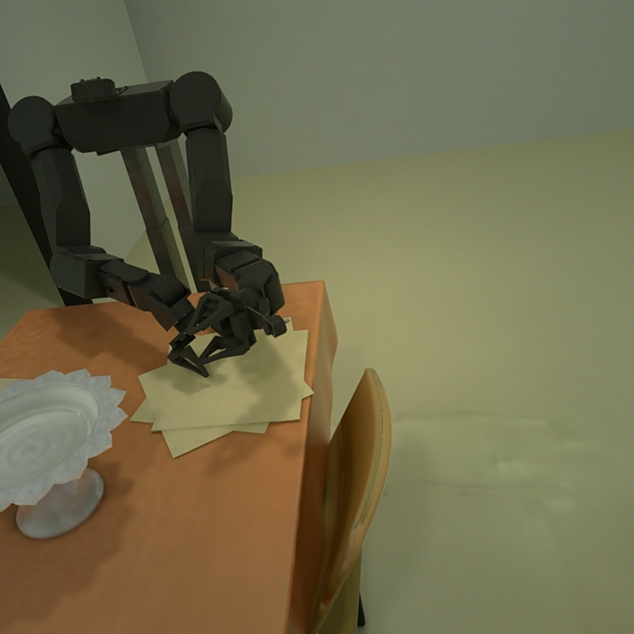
The z-distance from the camera to the pedestal dish located at x=59, y=439 is 0.92 meters.
Judging by eye, the brown chair located at x=364, y=446 is 0.95 meters from the camera.
Depth comparison of pixel x=83, y=351 and pixel x=551, y=316: the farther is pixel x=551, y=316.
Along the camera's viewing axis, pixel x=72, y=247 is 1.36 meters out.
In this image, the depth of pixel x=224, y=456 is roughly 1.02 meters.
The distance between the lens and pixel x=443, y=600 is 1.52 meters.
